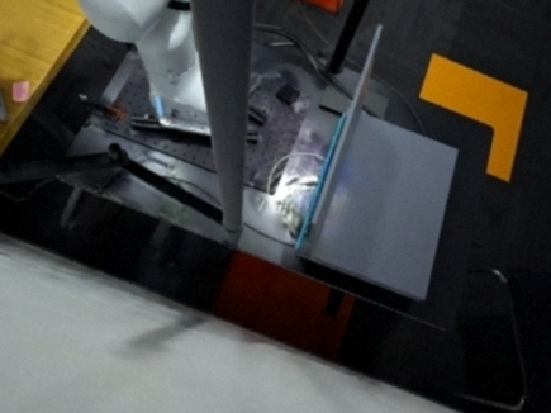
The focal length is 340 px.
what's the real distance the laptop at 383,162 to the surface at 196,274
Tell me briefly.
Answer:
Somewhere around 105.2 cm.
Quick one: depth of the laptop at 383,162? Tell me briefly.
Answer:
About 79.0 cm.
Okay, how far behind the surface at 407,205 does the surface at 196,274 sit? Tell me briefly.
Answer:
77.4 cm farther.
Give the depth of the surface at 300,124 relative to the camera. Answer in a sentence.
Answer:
Its depth is about 88.6 cm.
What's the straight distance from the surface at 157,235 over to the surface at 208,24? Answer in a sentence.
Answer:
I get 137.0 cm.
